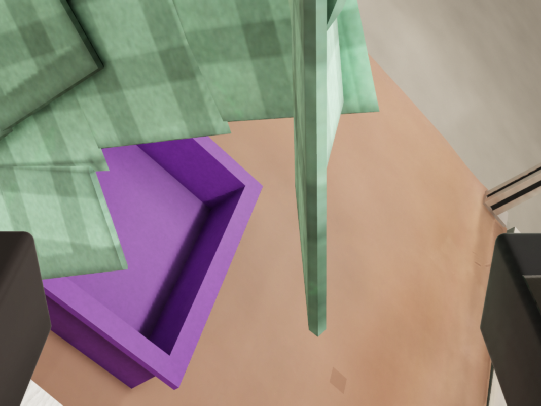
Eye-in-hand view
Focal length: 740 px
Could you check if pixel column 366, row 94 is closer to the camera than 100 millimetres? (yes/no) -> no
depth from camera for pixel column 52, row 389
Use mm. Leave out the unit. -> 687
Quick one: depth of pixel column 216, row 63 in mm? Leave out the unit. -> 296
